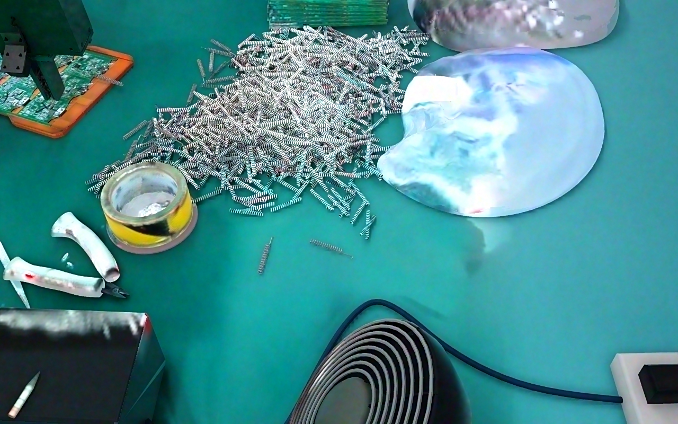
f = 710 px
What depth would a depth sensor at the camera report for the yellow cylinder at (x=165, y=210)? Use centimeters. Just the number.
78.7
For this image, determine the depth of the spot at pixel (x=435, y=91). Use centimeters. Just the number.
94.7
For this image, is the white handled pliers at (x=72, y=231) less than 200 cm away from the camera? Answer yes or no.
yes
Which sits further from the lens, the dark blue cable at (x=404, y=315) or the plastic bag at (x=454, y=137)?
plastic bag
